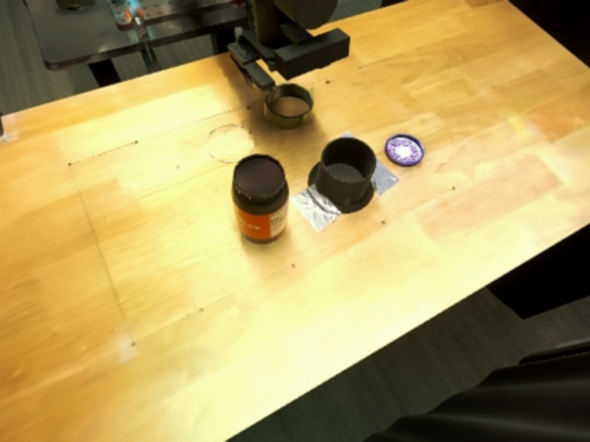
the tape roll at (295,122) distance from viewpoint: 0.603 metres
the surface at (536,203) range from camera: 0.570 metres
sensor-to-jelly jar at (259,192) distance: 0.412 metres
